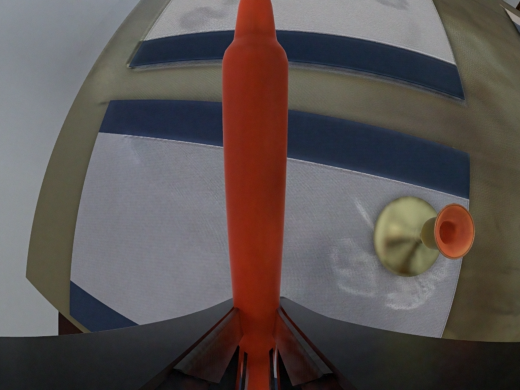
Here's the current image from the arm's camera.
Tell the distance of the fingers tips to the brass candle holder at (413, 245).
0.152 m

